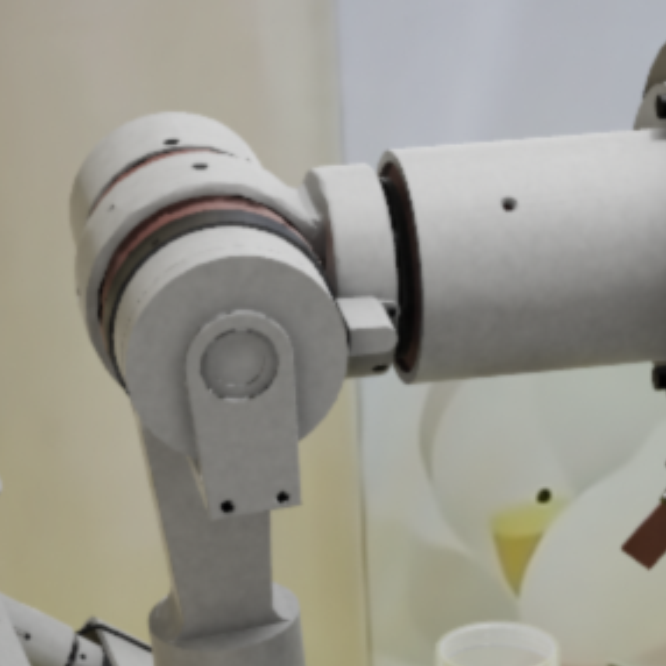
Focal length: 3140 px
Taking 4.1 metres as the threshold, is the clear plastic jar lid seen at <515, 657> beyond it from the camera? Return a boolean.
False
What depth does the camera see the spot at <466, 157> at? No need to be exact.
1.2 metres
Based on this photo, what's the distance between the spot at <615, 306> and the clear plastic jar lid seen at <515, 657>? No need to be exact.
0.6 metres
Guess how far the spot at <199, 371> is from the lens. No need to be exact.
1.2 metres
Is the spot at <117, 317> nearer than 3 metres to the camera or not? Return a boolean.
True
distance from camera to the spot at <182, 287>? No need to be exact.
1.1 metres
